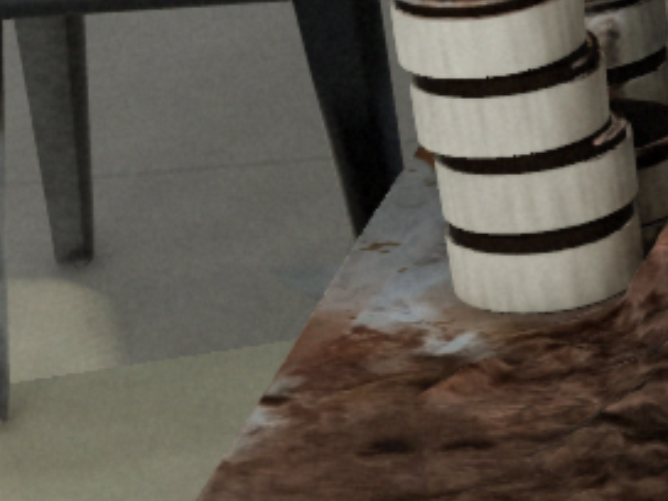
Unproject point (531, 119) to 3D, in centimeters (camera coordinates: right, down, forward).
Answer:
(9.3, -6.2, 204.5)

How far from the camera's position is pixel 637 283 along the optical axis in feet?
6.727

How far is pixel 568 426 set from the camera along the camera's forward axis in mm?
1942

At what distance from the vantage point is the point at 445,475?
190.8 centimetres

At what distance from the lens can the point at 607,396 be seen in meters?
1.963

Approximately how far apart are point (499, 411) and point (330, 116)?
6.537 feet

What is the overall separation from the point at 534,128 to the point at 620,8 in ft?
0.801

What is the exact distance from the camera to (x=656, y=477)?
185.1cm

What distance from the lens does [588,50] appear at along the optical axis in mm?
2062

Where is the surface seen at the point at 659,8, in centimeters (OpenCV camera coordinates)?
(17.2, -12.8, 229.3)

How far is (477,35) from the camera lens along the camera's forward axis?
2.031 meters

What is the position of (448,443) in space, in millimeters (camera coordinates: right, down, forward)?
(51, 87, 1941)

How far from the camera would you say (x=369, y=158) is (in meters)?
3.950

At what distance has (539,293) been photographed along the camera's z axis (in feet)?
6.791
